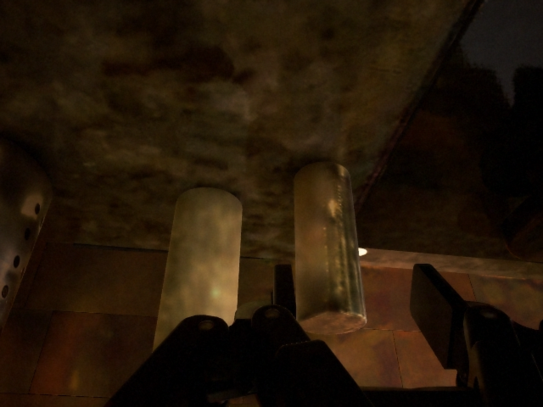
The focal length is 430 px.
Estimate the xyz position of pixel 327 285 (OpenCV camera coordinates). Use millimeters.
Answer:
(23, 34, 176)

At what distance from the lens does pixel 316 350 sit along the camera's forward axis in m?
0.096

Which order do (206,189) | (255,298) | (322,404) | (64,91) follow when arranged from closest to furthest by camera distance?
(322,404)
(64,91)
(206,189)
(255,298)

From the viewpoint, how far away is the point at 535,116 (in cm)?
18.3

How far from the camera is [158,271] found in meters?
0.286

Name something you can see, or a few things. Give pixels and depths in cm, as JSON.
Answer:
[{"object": "small cylinder", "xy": [339, 275], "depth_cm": 17.9}]

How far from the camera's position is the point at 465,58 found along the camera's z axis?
15.9cm

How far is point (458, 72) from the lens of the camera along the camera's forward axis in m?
0.164

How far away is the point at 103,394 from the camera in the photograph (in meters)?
0.241

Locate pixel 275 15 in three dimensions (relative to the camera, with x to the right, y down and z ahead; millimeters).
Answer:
(1, -66, 151)

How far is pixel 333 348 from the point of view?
0.273 m

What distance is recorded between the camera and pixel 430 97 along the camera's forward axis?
0.573 feet

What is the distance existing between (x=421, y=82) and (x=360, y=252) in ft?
0.461

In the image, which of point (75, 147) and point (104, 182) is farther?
point (104, 182)

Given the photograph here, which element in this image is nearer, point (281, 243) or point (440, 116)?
point (440, 116)

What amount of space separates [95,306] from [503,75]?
9.94 inches

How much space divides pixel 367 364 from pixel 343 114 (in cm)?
16.6

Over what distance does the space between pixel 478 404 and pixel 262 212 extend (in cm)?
17.6
